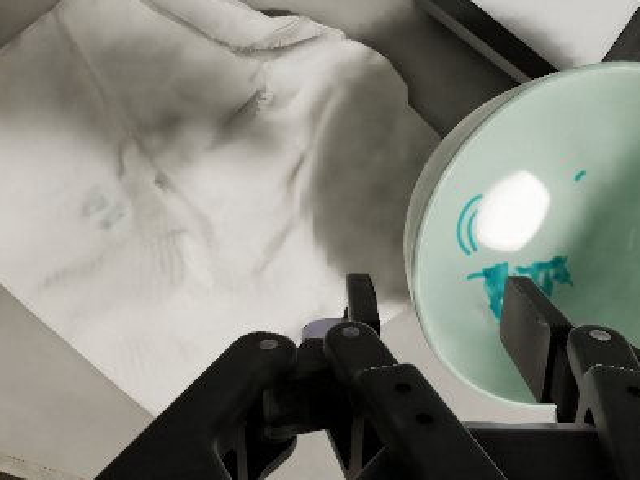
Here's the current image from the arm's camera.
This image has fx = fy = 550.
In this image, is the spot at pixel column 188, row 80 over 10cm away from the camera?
yes

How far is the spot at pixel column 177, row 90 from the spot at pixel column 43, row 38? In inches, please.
Best guess: 2.4in.

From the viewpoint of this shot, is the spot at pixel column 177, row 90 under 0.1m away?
no

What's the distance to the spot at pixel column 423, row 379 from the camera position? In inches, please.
That's 3.8in.

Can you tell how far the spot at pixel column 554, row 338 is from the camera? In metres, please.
0.130m, roughly.

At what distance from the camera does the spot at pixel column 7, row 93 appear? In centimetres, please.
The depth is 23.8cm.

